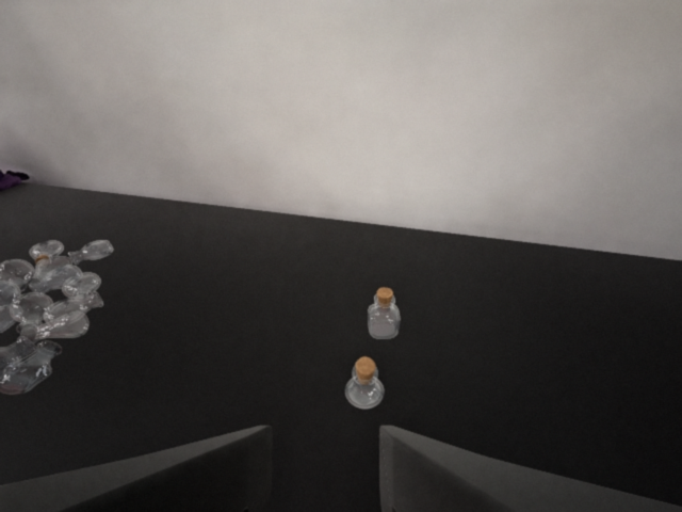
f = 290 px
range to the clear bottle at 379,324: 144 mm
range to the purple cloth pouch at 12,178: 379 mm
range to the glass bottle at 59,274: 193 mm
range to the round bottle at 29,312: 162 mm
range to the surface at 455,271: 199 mm
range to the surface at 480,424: 116 mm
